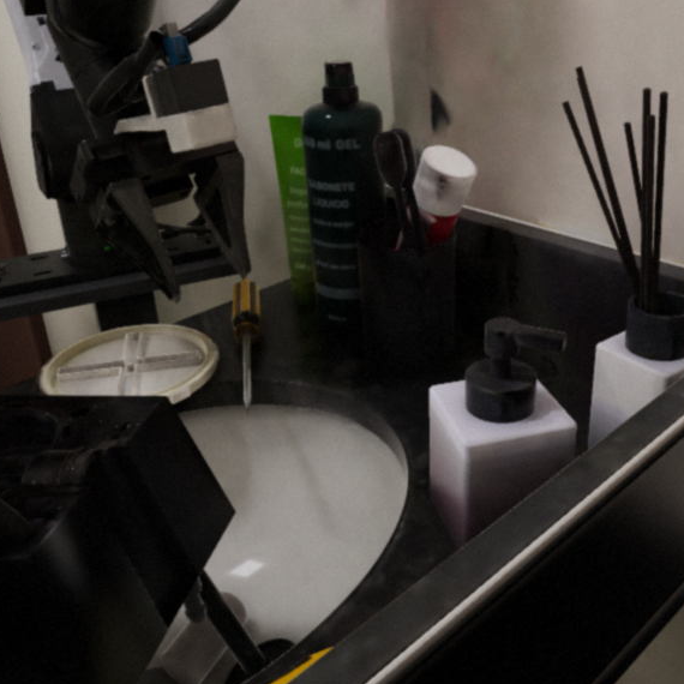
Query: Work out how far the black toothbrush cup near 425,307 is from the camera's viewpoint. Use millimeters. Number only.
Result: 536
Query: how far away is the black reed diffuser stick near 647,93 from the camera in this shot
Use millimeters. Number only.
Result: 320
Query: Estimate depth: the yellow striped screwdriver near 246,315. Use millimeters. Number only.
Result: 605
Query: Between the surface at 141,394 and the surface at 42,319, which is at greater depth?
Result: surface at 42,319
